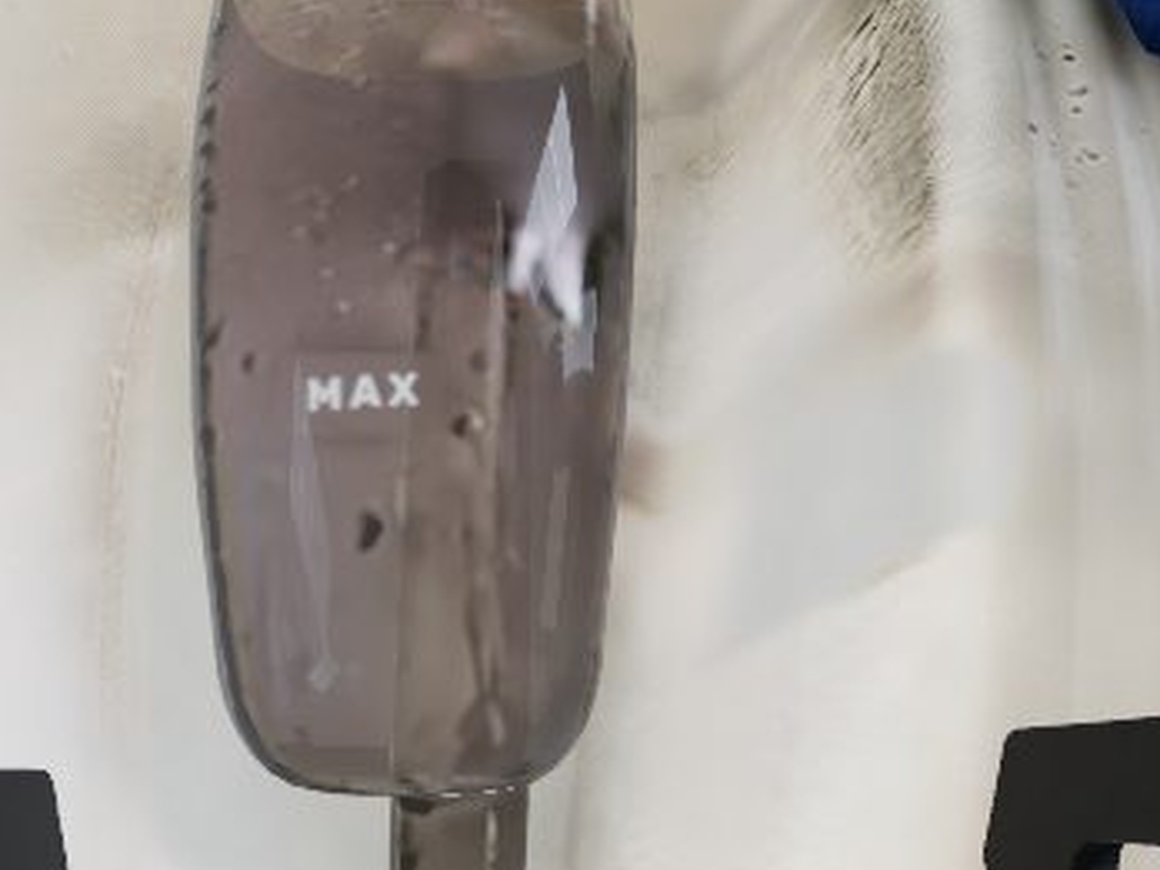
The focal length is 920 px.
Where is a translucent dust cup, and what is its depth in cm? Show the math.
Location: (428, 248)
Endpoints: (190, 411), (625, 411)
Span in the image = 625 - 190 = 435 px
True span ~ 9.2 cm
Distance from the camera = focal length * true span / span in the image = 920 * 9.2 / 435 = 19.5 cm
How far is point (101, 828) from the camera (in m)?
0.207
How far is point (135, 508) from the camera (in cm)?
25.8
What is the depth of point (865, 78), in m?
0.202
